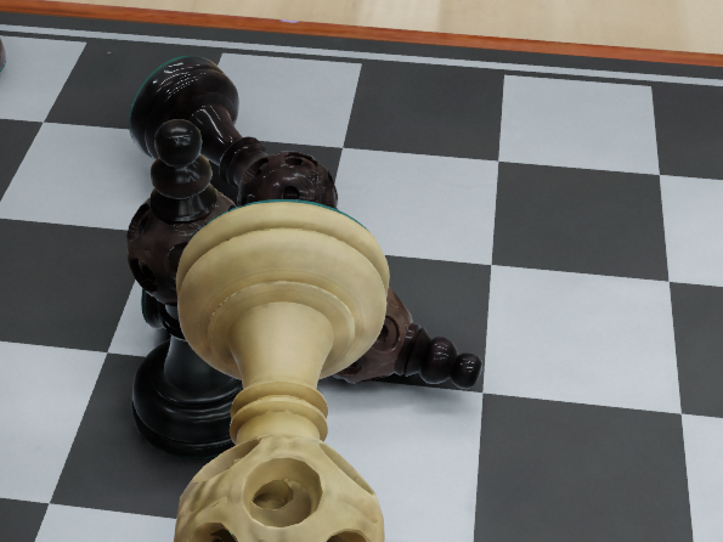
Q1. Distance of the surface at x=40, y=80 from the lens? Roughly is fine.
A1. The camera is 31cm from the surface at x=40, y=80.

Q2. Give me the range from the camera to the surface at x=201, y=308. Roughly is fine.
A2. Approximately 15cm.

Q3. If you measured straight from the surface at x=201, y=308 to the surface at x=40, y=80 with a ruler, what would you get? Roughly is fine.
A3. Looks like 18cm.

